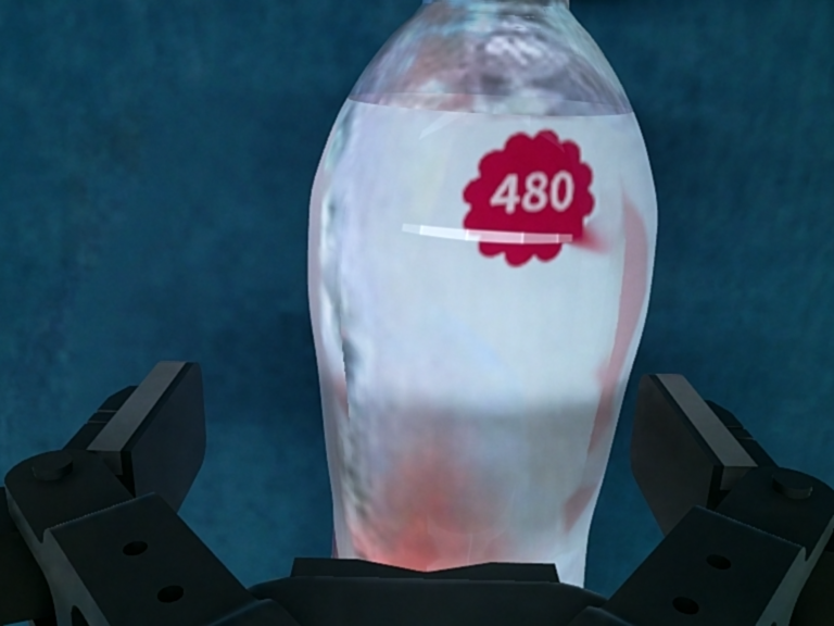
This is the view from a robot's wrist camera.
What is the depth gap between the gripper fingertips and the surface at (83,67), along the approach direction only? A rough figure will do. About 2 inches
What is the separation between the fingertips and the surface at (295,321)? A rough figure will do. About 2 inches
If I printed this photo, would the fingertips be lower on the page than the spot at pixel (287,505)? No
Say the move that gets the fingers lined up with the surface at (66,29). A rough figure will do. Left: 3 inches; up: 3 inches
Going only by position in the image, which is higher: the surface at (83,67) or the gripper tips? The surface at (83,67)
